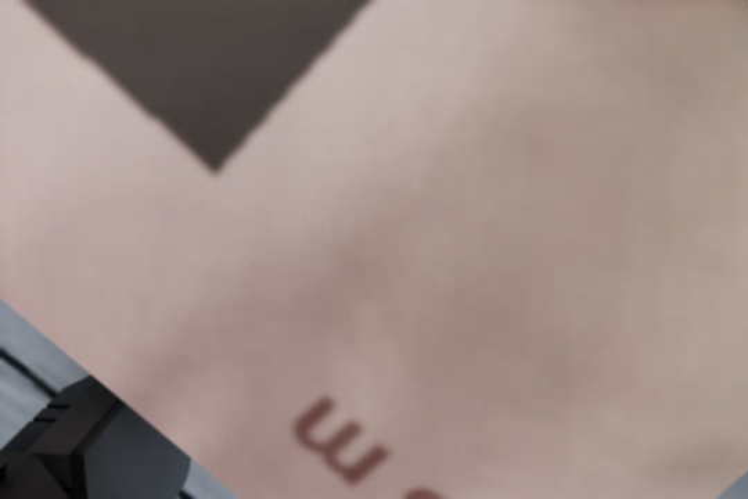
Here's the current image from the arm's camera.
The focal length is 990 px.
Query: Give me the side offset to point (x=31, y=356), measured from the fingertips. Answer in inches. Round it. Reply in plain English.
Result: Close to 3 inches left.
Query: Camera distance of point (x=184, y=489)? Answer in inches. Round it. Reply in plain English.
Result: 7 inches or so.
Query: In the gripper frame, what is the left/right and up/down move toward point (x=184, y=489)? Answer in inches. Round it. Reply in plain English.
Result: I'd say 2 inches left and 1 inch down.
